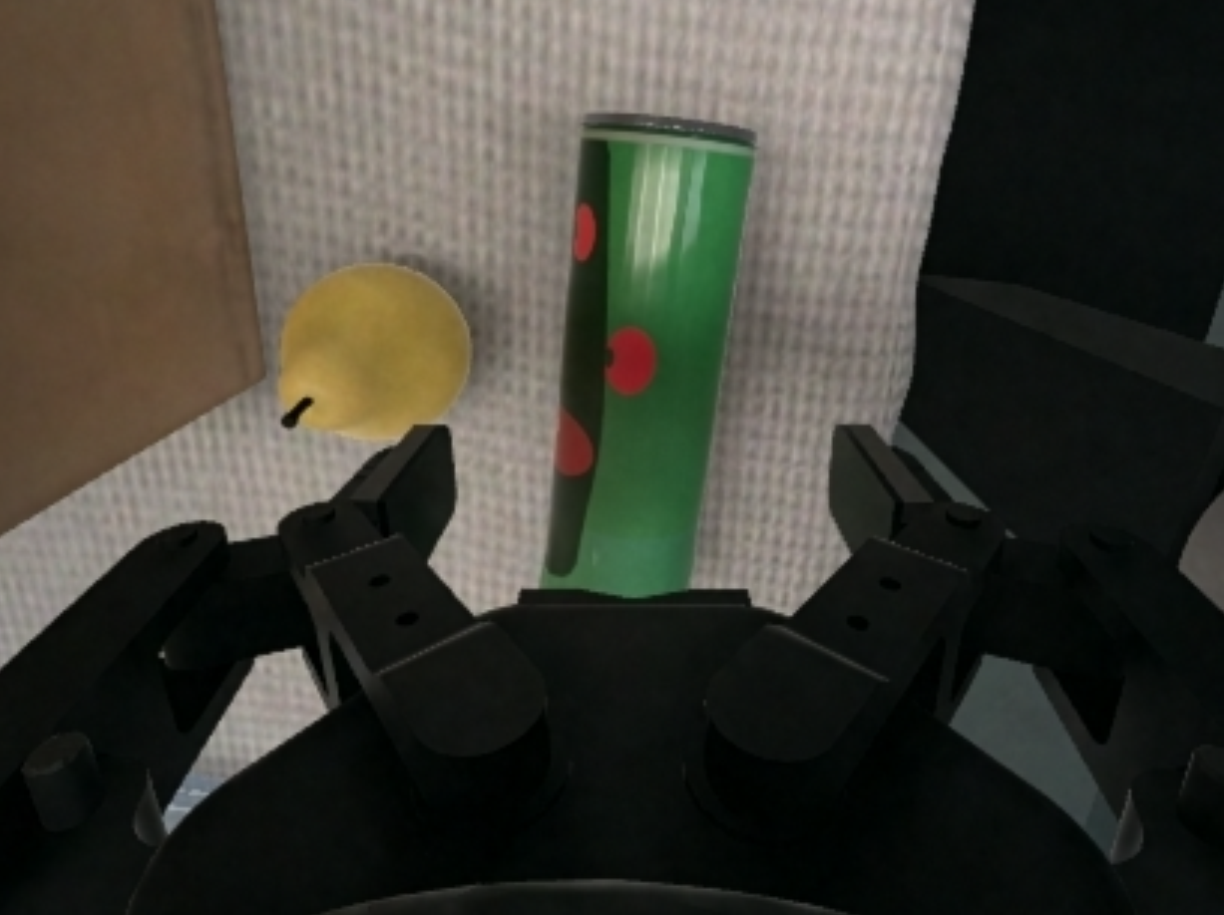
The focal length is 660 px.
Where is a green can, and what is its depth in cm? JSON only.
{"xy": [626, 207], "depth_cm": 22.7}
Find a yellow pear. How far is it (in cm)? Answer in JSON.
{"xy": [360, 375], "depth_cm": 22.8}
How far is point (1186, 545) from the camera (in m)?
0.325
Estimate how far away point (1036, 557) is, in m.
0.100
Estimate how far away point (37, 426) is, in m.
0.204
